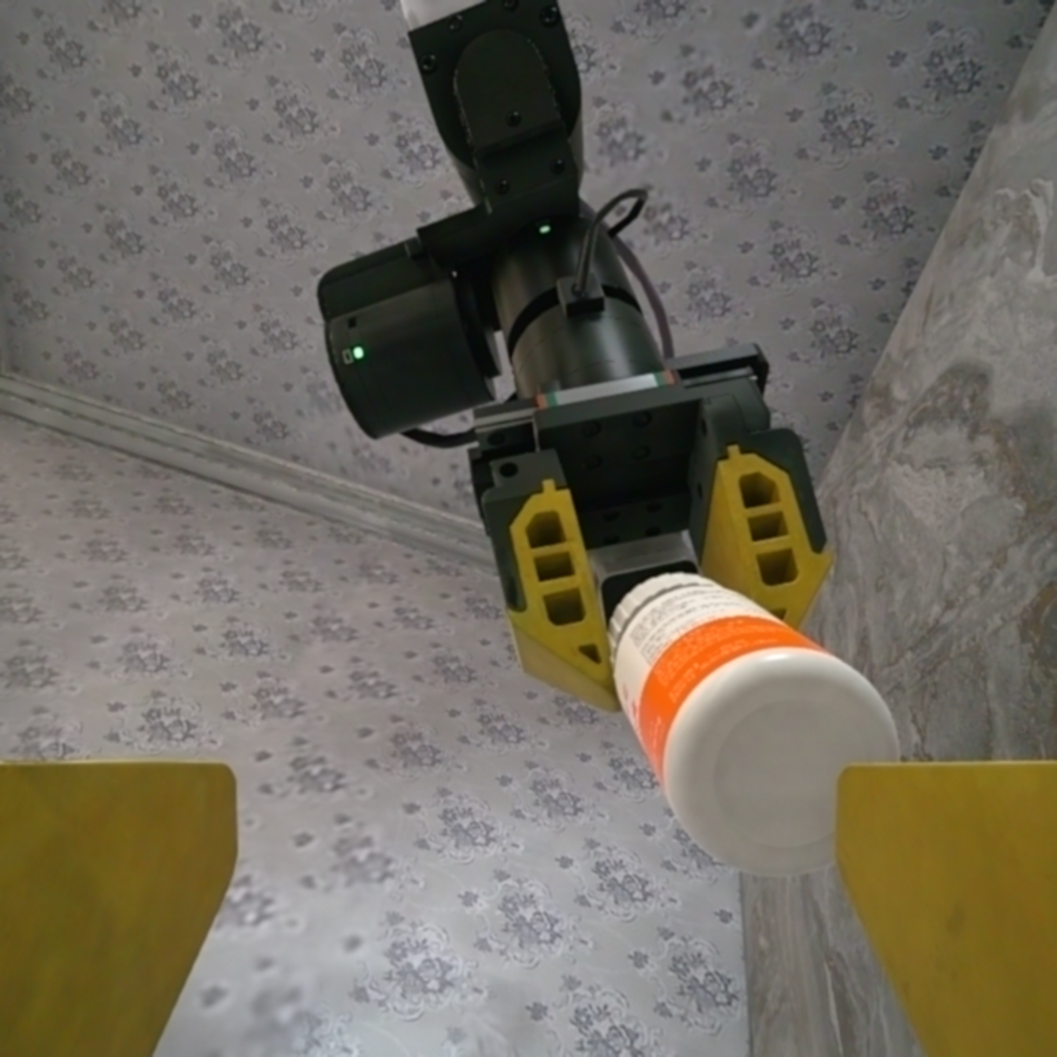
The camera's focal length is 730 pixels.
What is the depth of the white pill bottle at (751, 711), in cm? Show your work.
Real size ≈ 4.1 cm
Edges: (679, 822), (803, 635)
Size in the image = √((803 - 679)² + (822 - 635)²) = 224 px
Depth = focal length × real size / size in the image = 730 × 4.1 / 224 = 13.4 cm
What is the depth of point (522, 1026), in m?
0.46
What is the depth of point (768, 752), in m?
0.13
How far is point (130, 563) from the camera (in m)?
0.76
